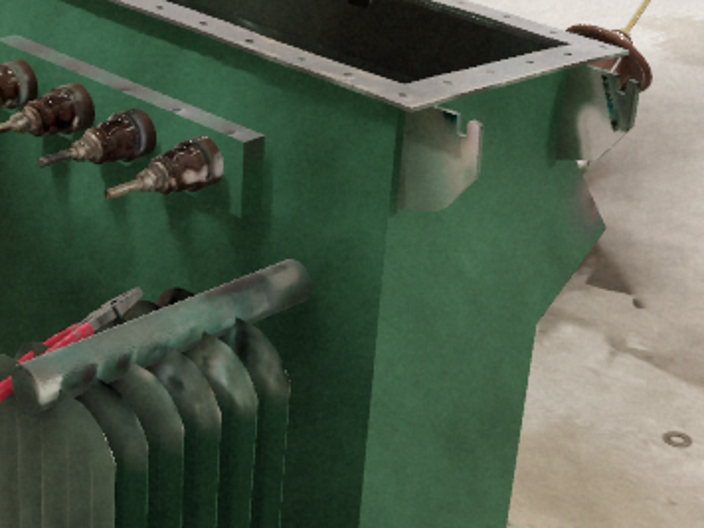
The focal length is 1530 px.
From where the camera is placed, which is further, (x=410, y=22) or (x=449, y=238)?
(x=410, y=22)

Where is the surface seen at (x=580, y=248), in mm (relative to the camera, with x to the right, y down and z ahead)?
(268, -18, 1818)

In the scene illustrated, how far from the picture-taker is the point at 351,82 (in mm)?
1424

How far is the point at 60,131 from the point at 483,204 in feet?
1.546

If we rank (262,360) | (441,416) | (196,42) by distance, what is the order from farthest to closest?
(441,416) → (196,42) → (262,360)

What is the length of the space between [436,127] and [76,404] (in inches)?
16.41

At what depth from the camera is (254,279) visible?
1.543 metres

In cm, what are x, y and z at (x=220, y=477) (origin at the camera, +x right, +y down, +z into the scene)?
(-13.0, 21.2, 151.4)

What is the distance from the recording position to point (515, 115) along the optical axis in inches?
62.83

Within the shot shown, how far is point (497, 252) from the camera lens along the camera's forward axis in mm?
1665

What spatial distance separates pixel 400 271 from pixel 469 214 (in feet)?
0.368

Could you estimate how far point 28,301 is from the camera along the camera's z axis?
195.0 cm

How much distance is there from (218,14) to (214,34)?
0.495 meters

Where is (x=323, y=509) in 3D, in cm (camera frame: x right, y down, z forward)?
(-3.1, 26.9, 167.7)

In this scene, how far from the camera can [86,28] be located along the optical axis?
1.711 m

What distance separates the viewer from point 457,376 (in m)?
1.694

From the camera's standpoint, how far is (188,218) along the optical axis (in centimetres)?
168.7

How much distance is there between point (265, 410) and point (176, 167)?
10.34 inches

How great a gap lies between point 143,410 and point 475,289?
42.3 centimetres

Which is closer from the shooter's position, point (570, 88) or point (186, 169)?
point (186, 169)

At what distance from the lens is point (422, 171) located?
1.456 meters

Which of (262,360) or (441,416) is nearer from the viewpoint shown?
(262,360)

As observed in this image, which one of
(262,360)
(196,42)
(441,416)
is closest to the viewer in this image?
(262,360)
